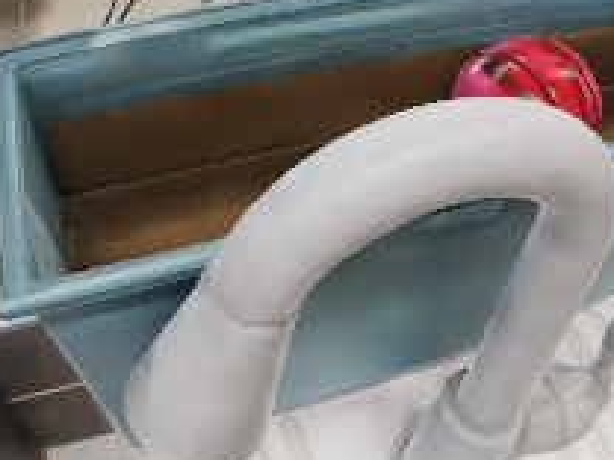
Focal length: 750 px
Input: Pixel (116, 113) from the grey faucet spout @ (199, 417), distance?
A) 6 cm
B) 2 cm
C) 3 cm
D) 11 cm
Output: D
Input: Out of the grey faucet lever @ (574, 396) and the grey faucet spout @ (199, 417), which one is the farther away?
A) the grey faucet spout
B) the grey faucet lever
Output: B
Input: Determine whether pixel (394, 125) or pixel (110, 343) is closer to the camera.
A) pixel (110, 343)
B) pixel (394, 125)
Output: B
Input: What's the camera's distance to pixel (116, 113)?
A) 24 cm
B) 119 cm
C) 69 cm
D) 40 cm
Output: A
